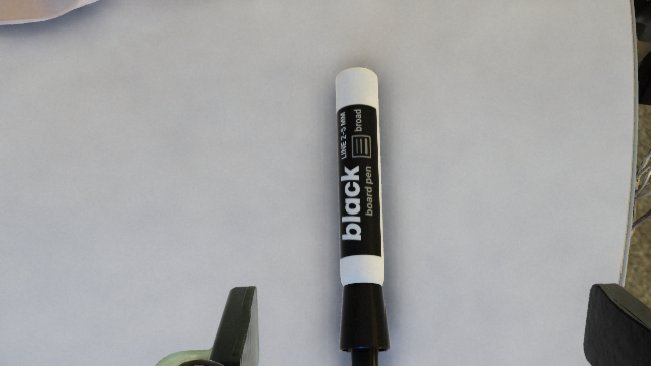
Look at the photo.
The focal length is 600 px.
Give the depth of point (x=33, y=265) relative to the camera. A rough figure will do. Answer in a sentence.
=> It's 24 centimetres away.
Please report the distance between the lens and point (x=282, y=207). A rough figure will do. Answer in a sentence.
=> It's roughly 25 centimetres from the lens.
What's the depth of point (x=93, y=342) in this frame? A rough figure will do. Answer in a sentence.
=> It's about 23 centimetres away.
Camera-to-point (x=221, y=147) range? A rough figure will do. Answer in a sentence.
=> That's 26 centimetres.
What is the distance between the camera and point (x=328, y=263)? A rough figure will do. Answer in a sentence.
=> Point (x=328, y=263) sits about 24 centimetres away.
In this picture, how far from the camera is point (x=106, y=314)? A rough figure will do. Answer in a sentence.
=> I'd estimate 23 centimetres.
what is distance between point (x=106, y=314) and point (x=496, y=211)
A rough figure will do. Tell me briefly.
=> Just about 16 centimetres.
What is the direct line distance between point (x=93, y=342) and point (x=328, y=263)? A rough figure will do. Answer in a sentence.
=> I'd say 9 centimetres.
